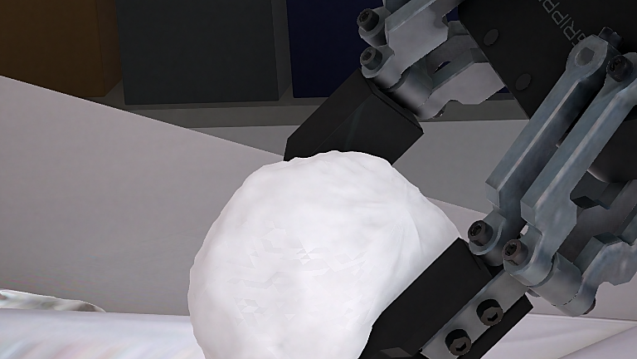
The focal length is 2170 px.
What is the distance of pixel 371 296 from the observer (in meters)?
0.49

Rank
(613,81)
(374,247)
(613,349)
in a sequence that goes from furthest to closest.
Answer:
(613,349), (374,247), (613,81)

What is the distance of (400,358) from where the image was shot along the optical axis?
19.51 inches

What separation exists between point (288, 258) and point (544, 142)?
6.6 cm

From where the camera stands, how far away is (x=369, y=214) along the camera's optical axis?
50.3 cm

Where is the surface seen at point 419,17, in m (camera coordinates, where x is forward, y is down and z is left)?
(0.527, -0.039, -0.024)

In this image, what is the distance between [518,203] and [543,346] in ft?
1.09

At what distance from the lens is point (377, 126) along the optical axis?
0.54 meters

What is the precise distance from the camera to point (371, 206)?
50.4cm

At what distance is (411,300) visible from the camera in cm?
49.0

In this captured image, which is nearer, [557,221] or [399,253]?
[557,221]

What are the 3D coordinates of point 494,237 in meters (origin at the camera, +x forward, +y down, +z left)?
(0.479, 0.013, -0.039)

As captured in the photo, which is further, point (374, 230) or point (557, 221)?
point (374, 230)

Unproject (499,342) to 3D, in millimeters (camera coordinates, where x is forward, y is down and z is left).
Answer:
(811, 61, -68)

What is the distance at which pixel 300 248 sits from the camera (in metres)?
0.50

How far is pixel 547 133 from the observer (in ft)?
1.56

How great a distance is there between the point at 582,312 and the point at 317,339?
0.199ft

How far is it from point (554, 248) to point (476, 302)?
0.96 inches

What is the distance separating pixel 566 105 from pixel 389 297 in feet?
0.20

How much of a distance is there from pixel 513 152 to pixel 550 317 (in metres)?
0.36

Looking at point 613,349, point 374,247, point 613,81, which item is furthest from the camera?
point 613,349

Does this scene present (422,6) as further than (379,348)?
Yes

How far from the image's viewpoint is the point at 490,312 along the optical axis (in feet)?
1.59
